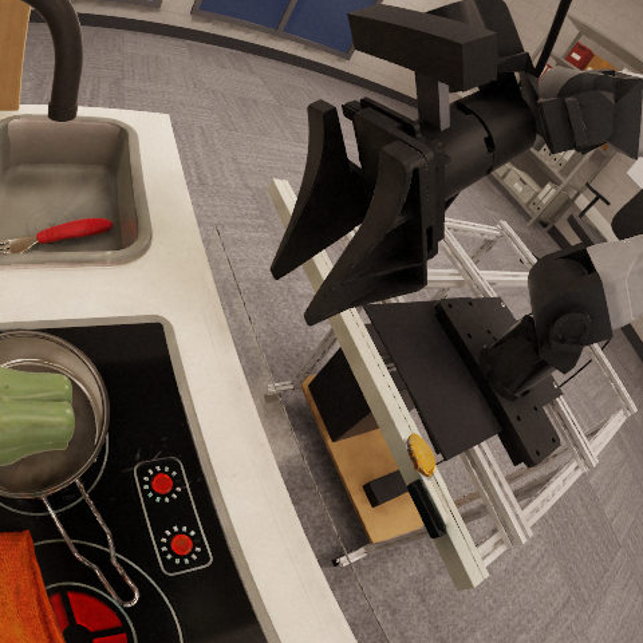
Question: Need to know the nearer one: the green toy bell pepper located at x=3, y=430 or the point at x=280, y=521.
Answer: That would be the green toy bell pepper located at x=3, y=430.

Question: For the log: distance between the point at x=626, y=105 and the green toy bell pepper located at x=3, y=430, in centimeters? No need to be exact.
Answer: Somewhere around 39 cm.

Question: From the camera's point of view, is the fork located at x=95, y=228 more than 27 cm away? (yes/no)
Answer: yes

Question: please estimate depth for the point at x=122, y=117
(in centimeters) No need to be exact.
Answer: Maybe 41 cm.

Question: Which one is deeper in the image, the point at x=18, y=31 or the point at x=612, y=134?
Answer: That would be the point at x=18, y=31.

